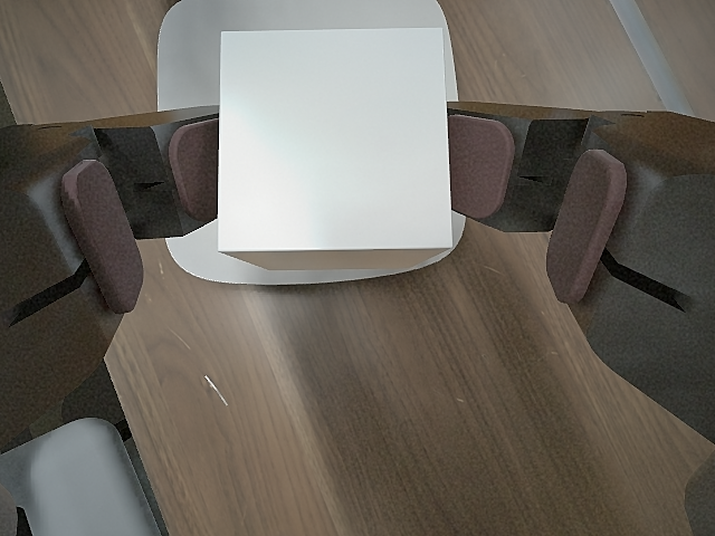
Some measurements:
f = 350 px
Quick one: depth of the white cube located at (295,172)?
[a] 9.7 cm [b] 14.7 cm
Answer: a
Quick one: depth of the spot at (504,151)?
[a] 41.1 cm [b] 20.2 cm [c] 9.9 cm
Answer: c
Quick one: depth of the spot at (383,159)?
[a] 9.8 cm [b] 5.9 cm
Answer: a
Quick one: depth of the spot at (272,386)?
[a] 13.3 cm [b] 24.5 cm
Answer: b
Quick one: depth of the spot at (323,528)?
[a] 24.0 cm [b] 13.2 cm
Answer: a
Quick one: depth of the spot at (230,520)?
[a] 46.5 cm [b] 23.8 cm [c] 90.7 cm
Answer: b
